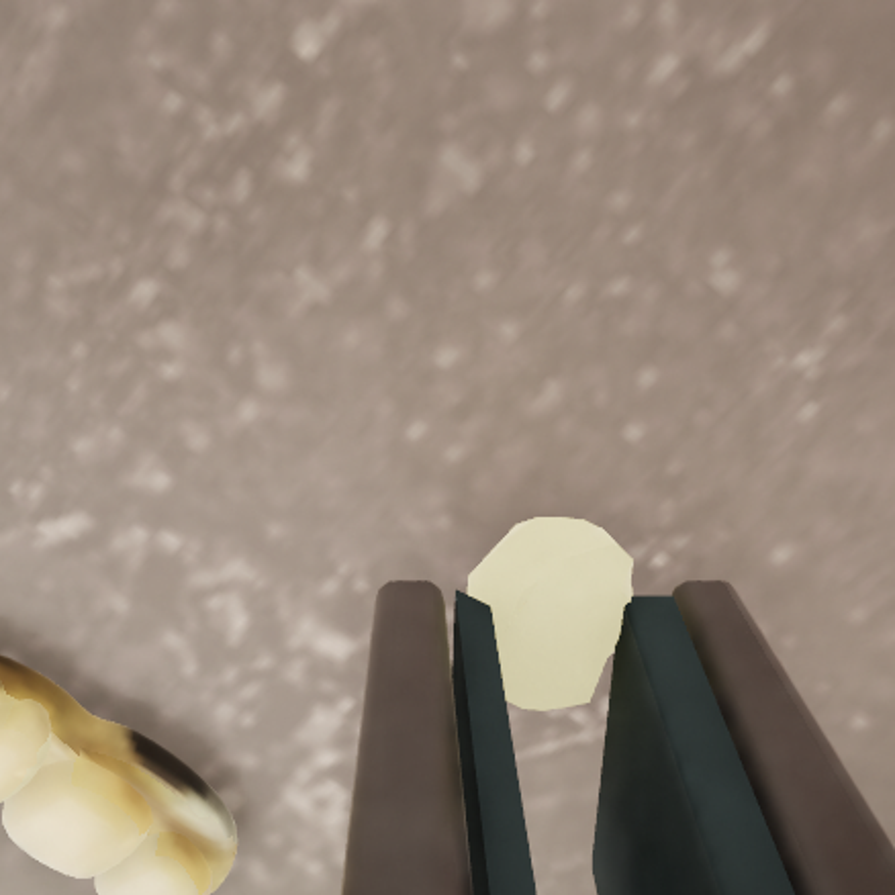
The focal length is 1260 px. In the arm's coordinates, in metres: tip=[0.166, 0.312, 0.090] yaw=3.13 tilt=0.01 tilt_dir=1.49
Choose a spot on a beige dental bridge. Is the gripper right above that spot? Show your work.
Beige dental bridge: pixel (115, 814)
Where the gripper would land: (503, 515)
Gap right in the picture: about -0.033 m
Gap up in the picture: about -0.023 m
Picture right, in the arm's axes = (cos(yaw), sin(yaw)) = (cos(3.13), sin(3.13)) = (-1.000, 0.012)
Picture up, in the arm's axes = (-sin(yaw), cos(yaw)) = (-0.012, -1.000)
Move = gap right * picture right + gap up * picture up = -0.033 * (-1.000, 0.012) + (-0.023) * (-0.012, -1.000) = (0.033, 0.023) m
Goal = tip + move = (0.166, 0.312) + (0.033, 0.023) = (0.199, 0.335) m
Length of the move = sqrt(0.033^2 + 0.023^2) = 0.040 m
Lined up (within 0.02 m)? 0.040 >= 0.02, so no
